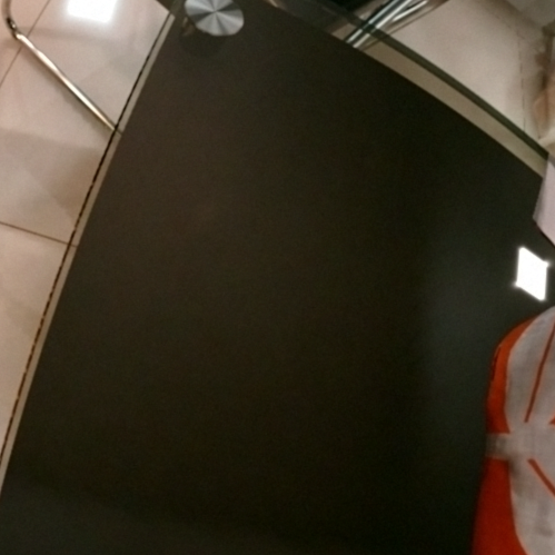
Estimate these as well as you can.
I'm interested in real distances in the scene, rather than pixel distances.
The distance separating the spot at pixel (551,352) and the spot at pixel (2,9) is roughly 934 mm.
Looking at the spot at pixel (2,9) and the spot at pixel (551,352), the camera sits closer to the spot at pixel (551,352).
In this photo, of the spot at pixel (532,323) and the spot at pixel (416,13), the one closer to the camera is the spot at pixel (532,323).
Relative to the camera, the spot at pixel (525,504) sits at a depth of 196 mm.
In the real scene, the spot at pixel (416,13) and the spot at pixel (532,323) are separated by 455 mm, point to point.
